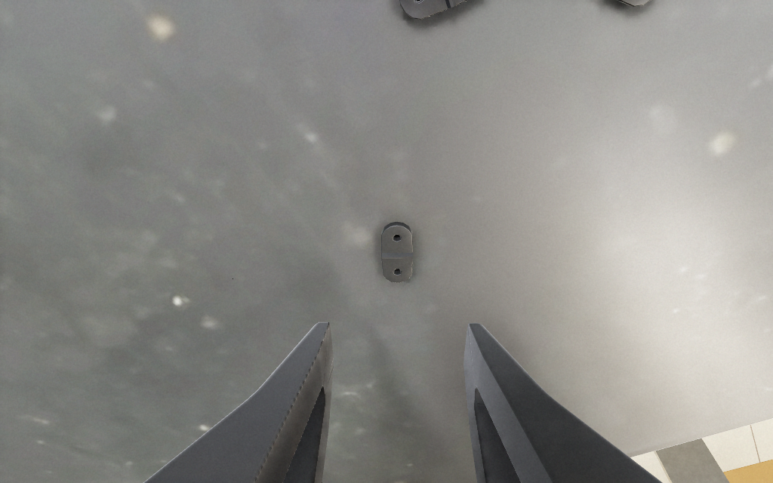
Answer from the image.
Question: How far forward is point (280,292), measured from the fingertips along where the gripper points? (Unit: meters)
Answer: 0.044 meters

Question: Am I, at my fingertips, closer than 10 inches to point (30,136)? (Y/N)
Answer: Y

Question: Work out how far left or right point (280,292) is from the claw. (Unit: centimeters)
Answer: left by 4.1 centimeters

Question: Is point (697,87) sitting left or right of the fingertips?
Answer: right

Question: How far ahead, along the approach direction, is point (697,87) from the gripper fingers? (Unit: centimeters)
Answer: 4.4 centimeters

